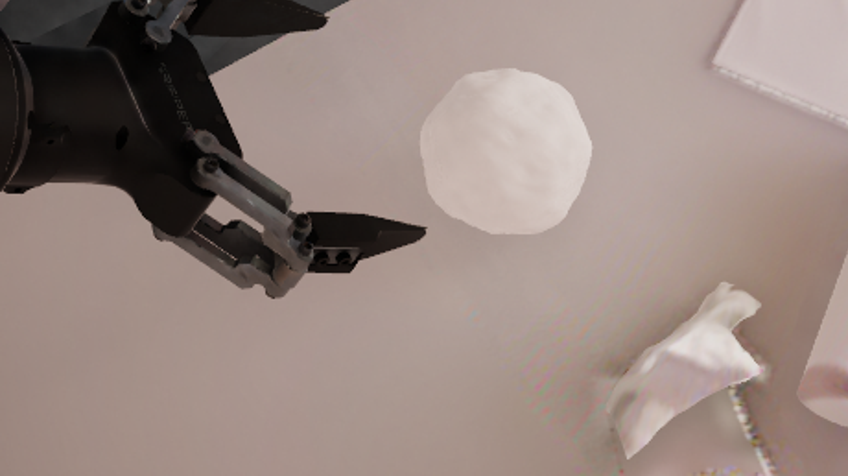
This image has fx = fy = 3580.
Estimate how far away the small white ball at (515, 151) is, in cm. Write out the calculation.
Physical span ≈ 6.9 cm
Edges: (420, 151), (591, 151)
Span in pixels = 591 − 420 = 171 px
Depth = focal length × physical span ÷ span in pixels = 3580 × 6.9 ÷ 171 = 144.5 cm
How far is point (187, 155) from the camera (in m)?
1.289
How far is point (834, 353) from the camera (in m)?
1.403
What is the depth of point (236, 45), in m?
1.723
